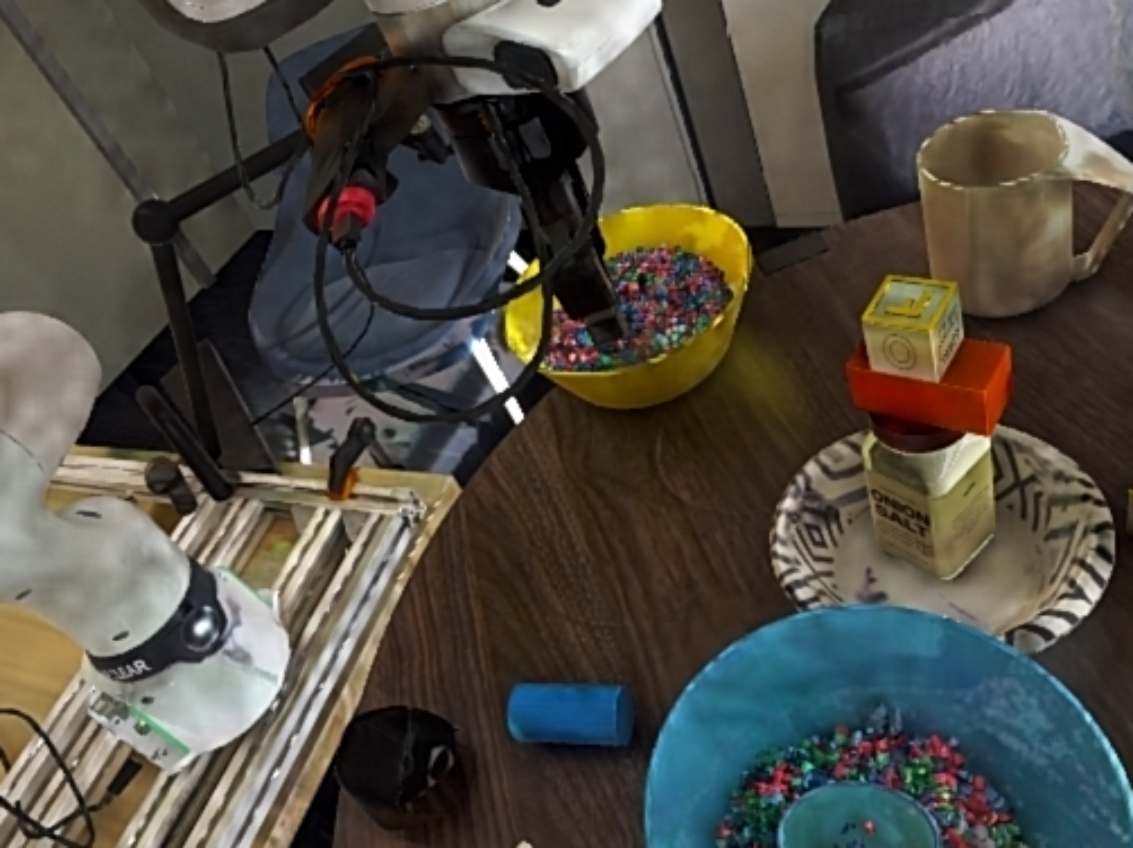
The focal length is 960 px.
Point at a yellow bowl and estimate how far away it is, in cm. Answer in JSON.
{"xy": [653, 375], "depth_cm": 60.9}
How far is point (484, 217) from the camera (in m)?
2.298
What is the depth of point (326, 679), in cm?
91.6
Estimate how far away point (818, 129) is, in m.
2.148
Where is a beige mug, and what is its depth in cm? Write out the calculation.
Position in the image: (976, 240)
Opposite edges: (1021, 108), (1047, 303)
Size in pixels = sqrt((1047 - 1021)^2 + (303 - 108)^2) = 197 px
Actual size ≈ 11.6 cm
Distance from the camera = focal length * actual size / size in pixels = 960 * 11.6 / 197 = 56.5 cm
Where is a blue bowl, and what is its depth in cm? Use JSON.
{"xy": [1057, 801], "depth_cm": 37.6}
